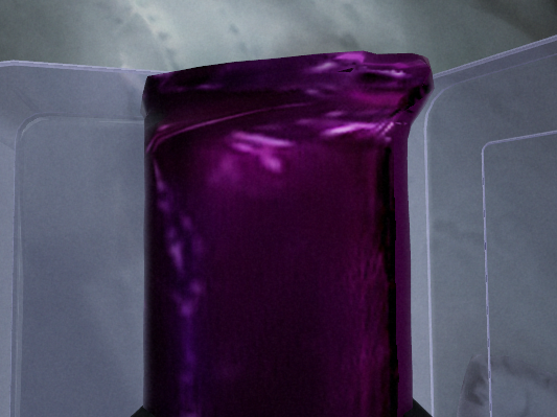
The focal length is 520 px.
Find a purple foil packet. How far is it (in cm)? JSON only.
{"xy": [294, 227], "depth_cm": 8.6}
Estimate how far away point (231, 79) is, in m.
0.10
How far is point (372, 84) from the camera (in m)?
0.09
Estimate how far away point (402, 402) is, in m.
0.09
